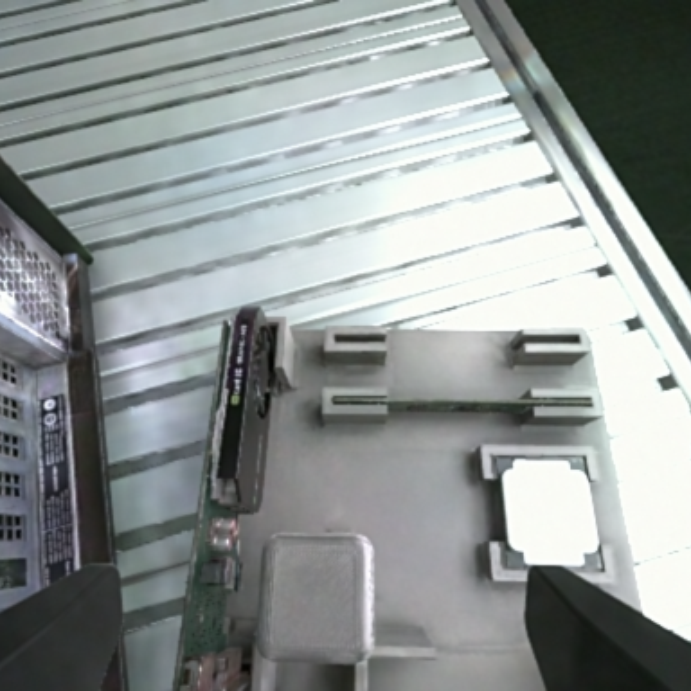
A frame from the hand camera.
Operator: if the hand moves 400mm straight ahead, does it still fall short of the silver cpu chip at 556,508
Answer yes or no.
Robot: no
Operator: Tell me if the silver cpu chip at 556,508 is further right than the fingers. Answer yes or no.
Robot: yes
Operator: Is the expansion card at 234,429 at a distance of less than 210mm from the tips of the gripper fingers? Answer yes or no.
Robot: yes
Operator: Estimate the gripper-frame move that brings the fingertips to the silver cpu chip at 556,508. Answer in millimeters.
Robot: right by 112mm, down by 74mm, forward by 161mm
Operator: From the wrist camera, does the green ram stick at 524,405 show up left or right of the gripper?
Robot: right
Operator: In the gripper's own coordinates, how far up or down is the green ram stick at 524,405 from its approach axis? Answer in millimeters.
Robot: down by 28mm
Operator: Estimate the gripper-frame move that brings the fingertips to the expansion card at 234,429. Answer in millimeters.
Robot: left by 40mm, down by 21mm, forward by 129mm
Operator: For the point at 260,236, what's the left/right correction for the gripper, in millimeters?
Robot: left by 52mm
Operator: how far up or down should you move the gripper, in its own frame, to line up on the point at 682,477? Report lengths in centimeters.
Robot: down by 7.0cm
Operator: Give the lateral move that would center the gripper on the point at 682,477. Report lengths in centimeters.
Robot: right by 19.3cm
